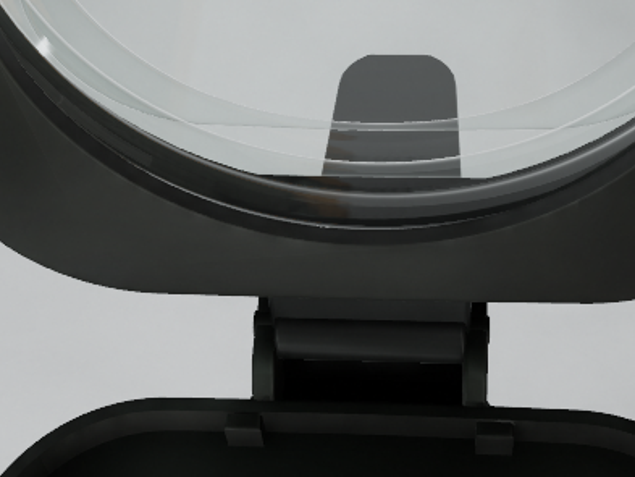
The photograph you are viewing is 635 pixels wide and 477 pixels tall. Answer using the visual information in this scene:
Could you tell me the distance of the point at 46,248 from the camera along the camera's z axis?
12.1cm

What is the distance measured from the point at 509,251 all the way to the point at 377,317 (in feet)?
0.053

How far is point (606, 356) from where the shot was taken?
1.029ft

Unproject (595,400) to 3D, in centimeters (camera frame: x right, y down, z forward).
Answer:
(6.7, 3.9, 32.7)

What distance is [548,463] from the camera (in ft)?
0.421

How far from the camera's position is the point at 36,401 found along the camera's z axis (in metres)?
0.335

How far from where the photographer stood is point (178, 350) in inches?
12.50

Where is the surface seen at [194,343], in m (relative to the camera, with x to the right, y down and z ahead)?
(-0.029, 0.024, 0.315)

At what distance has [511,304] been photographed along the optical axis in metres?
0.301

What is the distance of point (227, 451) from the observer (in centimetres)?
13.1

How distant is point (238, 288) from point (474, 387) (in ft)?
0.079

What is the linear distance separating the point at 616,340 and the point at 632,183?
20.6 centimetres

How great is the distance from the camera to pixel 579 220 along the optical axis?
0.370ft

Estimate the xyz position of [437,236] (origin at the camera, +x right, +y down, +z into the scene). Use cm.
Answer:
(1.0, 0.0, 11.7)

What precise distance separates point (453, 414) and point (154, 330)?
0.192 m

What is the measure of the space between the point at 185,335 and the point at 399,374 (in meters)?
0.184

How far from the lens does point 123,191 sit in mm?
115
